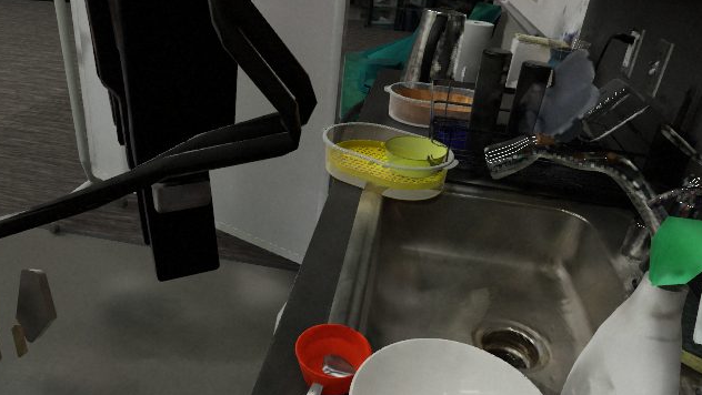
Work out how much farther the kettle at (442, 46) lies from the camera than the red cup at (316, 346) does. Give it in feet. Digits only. 3.0
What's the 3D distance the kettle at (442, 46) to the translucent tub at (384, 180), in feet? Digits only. 2.2
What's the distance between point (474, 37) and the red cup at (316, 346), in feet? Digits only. 4.3
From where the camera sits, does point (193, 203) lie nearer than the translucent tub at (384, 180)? yep
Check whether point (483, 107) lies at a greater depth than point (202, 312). nope
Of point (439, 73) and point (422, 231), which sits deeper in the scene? point (439, 73)
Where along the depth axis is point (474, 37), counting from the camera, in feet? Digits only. 5.5
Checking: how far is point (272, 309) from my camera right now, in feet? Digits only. 6.6
